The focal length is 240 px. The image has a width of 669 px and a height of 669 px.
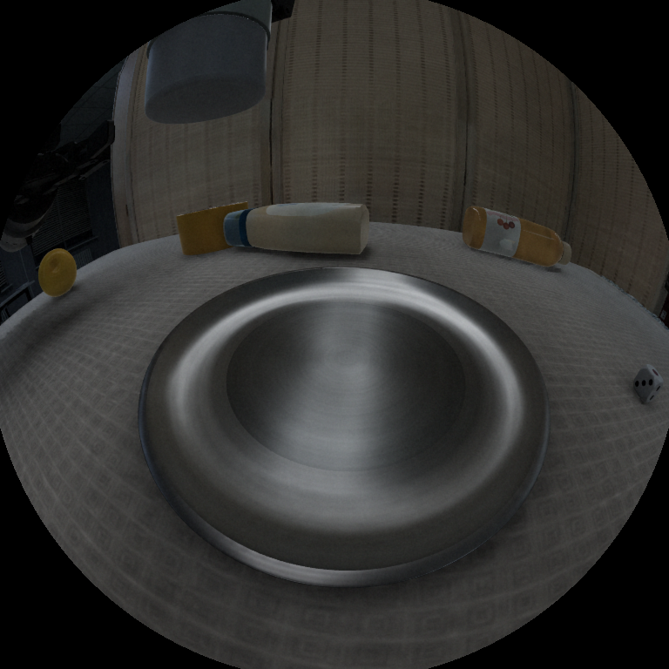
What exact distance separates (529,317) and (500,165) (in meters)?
0.608

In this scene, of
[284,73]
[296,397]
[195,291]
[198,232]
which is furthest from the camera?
[284,73]

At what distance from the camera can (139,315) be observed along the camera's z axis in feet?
0.392

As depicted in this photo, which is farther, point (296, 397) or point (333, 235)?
point (333, 235)

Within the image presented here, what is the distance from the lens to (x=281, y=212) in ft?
0.612

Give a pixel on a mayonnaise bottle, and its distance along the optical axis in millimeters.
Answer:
(335,233), 183 millimeters

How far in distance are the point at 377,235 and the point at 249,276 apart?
194 millimetres

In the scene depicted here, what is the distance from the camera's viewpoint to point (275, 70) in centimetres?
30.1

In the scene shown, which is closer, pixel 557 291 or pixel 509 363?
pixel 509 363

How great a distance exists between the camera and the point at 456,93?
11.99 inches

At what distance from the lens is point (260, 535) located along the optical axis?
3.1cm

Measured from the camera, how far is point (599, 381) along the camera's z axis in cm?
6.5

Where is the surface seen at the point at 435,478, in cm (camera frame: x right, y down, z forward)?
(2.3, 3.4, 4.5)

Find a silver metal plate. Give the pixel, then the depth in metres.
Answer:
(331, 447), 0.055 metres

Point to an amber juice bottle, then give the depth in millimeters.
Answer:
(478, 226), 238 millimeters

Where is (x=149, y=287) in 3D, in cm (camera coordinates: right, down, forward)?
(-16.2, -4.2, 16.3)

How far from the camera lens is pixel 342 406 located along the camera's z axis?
0.067 meters

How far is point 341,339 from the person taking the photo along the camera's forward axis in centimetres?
9.5

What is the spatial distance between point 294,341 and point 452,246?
262 millimetres

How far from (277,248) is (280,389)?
17.2 cm
